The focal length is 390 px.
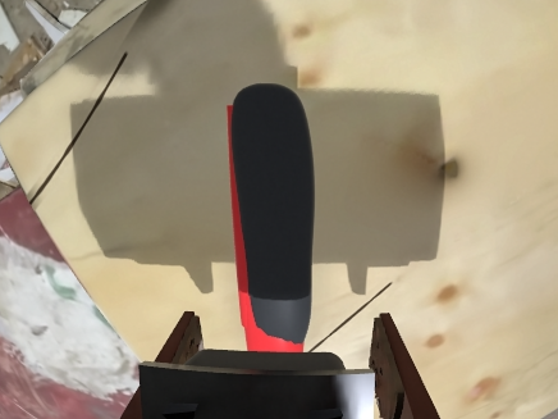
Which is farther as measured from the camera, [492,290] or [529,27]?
[492,290]

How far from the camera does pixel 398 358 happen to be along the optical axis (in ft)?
0.338

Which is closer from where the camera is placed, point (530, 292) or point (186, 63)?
point (186, 63)

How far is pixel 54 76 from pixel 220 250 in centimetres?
10.8

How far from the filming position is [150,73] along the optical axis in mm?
143

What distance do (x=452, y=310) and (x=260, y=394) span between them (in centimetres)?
15.4

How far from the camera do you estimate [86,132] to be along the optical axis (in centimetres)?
15.2

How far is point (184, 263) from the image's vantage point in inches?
6.53

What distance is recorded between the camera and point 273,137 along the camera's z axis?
0.128 m

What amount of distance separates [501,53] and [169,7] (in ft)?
0.447

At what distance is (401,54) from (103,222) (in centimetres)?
14.5

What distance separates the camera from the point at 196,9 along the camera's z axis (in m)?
0.135

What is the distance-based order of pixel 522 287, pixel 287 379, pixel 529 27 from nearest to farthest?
pixel 287 379 → pixel 529 27 → pixel 522 287

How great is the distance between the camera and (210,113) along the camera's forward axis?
147 mm

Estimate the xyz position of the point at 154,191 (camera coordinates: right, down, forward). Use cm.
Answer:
(-5.2, -0.7, 15.7)

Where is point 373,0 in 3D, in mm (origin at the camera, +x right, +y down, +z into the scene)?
(35, -80, 130)

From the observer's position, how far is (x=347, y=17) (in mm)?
133

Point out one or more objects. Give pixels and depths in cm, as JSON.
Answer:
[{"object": "pale offcut", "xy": [10, 35], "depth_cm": 55.6}]
